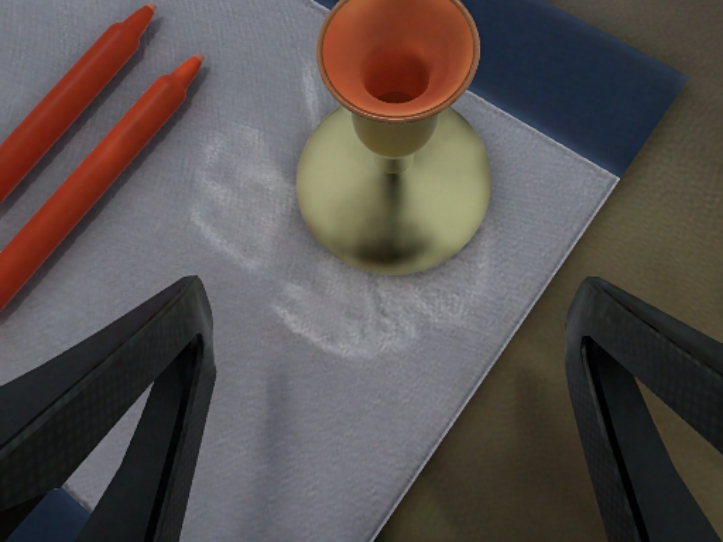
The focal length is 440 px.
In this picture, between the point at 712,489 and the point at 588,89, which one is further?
the point at 588,89

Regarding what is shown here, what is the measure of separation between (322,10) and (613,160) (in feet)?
0.418

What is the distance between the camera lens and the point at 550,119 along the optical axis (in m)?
0.164

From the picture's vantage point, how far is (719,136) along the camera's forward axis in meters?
0.164

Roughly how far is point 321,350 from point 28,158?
0.433ft

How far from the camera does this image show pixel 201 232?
0.163 meters

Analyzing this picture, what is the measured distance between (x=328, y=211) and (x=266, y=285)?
3.5 cm

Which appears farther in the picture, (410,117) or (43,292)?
(43,292)

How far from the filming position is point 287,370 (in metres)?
0.151

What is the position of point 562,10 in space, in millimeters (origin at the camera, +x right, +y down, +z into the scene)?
(79, -102, 172)

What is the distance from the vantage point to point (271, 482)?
0.473 ft

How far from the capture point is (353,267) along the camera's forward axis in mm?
157

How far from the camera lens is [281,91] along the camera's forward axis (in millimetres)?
172

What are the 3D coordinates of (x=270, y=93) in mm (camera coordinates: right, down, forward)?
(-36, -70, 172)

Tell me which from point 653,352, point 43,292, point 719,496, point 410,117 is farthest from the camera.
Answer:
point 43,292

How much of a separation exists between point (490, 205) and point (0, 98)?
20.1 cm

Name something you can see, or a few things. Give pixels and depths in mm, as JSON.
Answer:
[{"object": "red candle", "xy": [158, 106], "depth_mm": 163}, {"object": "brass candle holder", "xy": [413, 151], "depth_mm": 116}]

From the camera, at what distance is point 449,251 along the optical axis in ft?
0.493
